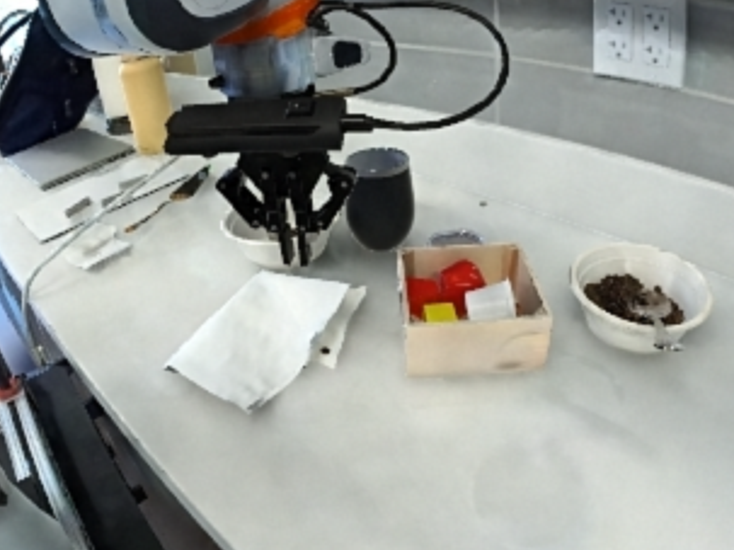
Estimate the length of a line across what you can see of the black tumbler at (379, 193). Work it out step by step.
Real span ≈ 13.3 cm
Opposite edges: (379, 147), (379, 251)
Span in pixels = 251 − 147 = 104 px
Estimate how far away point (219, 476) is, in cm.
43.8
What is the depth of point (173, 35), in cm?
33.0
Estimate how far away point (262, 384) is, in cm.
51.5
